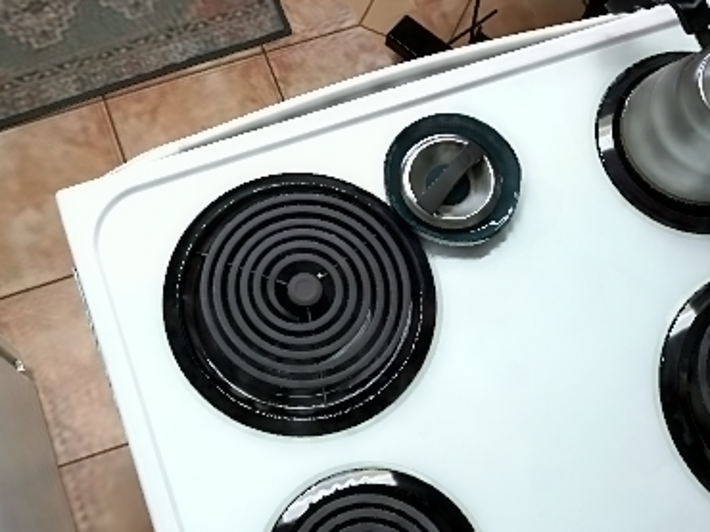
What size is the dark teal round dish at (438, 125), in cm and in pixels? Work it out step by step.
True span ≈ 12.8 cm
Opposite edges: (383, 179), (521, 179)
Apparent span = 521 - 383 = 138 px
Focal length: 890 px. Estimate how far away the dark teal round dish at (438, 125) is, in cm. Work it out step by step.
Distance = focal length · true span / apparent span = 890 · 12.8 / 138 = 82.6 cm
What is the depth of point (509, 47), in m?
0.96
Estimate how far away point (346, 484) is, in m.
0.75
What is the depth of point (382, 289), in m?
0.80
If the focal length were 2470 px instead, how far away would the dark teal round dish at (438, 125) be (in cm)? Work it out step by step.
Distance = focal length · true span / apparent span = 2470 · 12.8 / 138 = 229.1 cm
